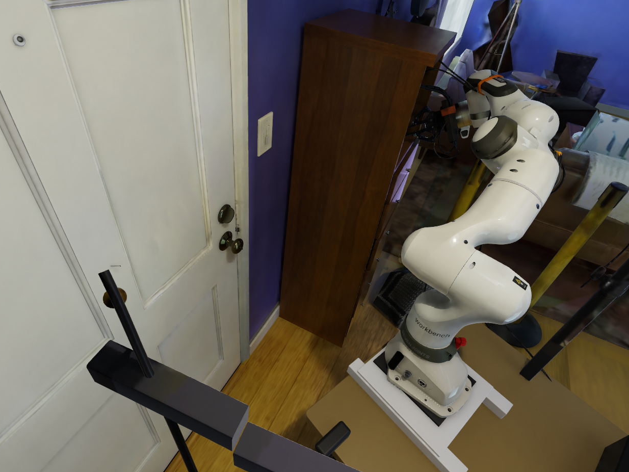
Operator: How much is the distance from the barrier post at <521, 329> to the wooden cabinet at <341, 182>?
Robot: 1.58 m.
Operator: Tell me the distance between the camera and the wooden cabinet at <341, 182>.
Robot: 1.35 m.
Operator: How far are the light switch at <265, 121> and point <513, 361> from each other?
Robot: 1.01 m.
